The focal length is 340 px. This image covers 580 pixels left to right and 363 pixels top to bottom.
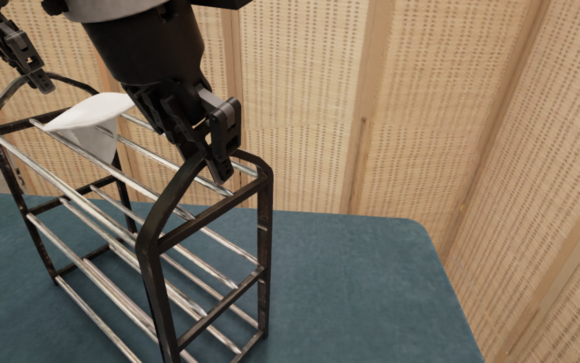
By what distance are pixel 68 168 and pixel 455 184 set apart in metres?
1.65

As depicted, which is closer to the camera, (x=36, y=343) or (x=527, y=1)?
(x=36, y=343)

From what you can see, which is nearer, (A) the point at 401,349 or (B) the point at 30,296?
(A) the point at 401,349

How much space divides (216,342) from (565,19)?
1194mm

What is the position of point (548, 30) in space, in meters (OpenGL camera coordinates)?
(0.751, 0.437, -0.978)

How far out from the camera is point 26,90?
1.30m

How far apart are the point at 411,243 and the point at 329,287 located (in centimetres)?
26.1

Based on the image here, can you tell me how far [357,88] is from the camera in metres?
1.04

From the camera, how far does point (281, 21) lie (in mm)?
1057

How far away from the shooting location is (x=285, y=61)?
3.657 ft

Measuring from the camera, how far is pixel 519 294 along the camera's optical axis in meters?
1.09

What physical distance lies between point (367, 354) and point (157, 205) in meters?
0.48

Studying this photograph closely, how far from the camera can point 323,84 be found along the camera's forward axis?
3.563 feet

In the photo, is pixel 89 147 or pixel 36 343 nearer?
pixel 89 147

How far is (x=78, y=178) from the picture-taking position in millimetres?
1514

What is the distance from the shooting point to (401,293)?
0.71m

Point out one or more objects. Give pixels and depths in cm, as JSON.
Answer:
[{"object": "white slipper", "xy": [76, 119], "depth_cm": 44.5}]

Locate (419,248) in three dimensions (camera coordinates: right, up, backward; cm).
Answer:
(31.8, -16.5, -82.7)
